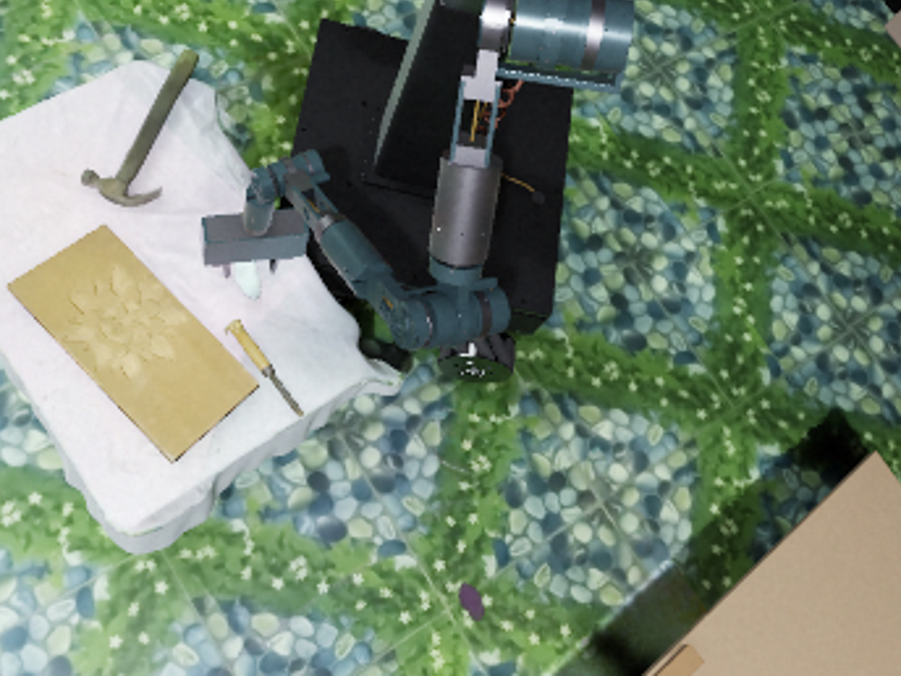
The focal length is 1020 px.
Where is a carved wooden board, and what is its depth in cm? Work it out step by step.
Location: (116, 294)
Edges: (52, 254), (217, 424)
Size in the image = √((217 − 52)² + (424 − 254)²) = 237 px
Physical size ≈ 36.5 cm
Distance = focal length × physical size / size in the image = 1020 × 36.5 / 237 = 157.1 cm
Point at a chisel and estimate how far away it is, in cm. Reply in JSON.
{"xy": [237, 326], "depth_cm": 157.7}
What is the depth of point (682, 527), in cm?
216.3
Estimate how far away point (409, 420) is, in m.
2.103
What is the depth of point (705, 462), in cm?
223.3
